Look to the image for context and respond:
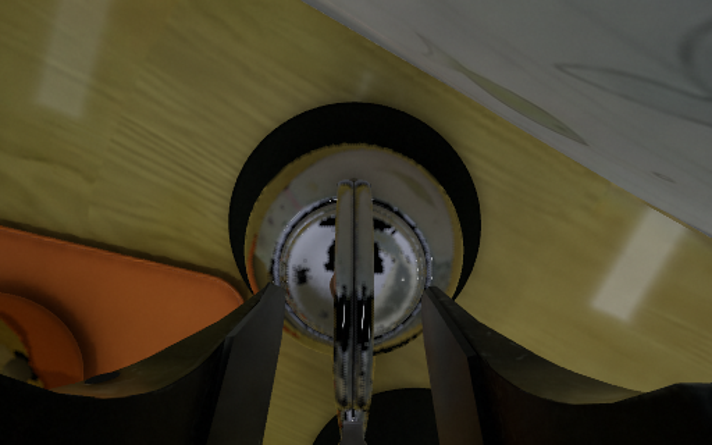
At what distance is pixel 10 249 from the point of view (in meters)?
0.30

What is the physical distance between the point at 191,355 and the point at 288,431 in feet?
0.96

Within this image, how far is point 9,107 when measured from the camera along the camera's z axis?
279 millimetres

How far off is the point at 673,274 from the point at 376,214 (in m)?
0.25

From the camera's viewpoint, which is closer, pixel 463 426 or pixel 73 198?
pixel 463 426

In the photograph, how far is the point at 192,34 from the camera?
26.7 centimetres

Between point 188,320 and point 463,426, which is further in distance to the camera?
point 188,320

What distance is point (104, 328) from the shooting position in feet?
1.03

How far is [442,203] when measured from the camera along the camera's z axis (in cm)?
22.2

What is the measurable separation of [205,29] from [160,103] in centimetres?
5.8

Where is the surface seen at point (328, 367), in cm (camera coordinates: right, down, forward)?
(-2.1, 11.5, 32.3)

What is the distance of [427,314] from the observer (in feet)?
0.44

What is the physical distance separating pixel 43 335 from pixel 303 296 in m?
0.20

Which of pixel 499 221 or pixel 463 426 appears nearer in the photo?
pixel 463 426

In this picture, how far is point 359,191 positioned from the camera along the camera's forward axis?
0.17m

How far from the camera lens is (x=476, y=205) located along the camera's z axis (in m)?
0.29

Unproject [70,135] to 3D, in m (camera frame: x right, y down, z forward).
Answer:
(-0.198, -0.060, 0.283)

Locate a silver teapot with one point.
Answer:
(412, 200)
